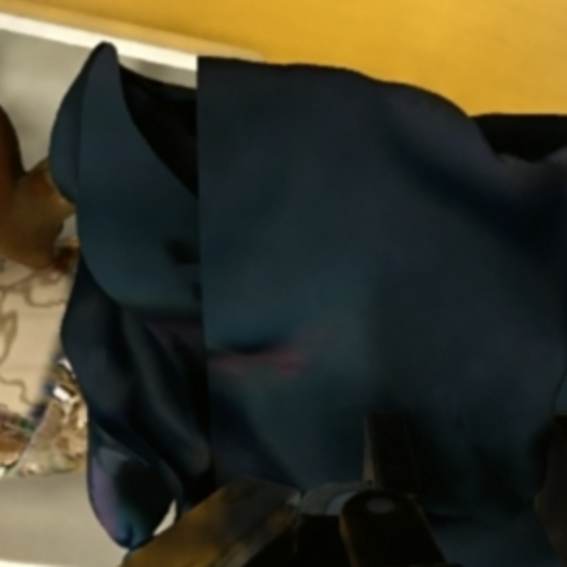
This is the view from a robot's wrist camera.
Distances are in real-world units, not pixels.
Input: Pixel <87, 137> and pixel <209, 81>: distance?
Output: 4.1 centimeters
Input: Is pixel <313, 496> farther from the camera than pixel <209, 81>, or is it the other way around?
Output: pixel <209, 81>
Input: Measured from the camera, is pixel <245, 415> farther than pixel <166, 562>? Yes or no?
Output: yes
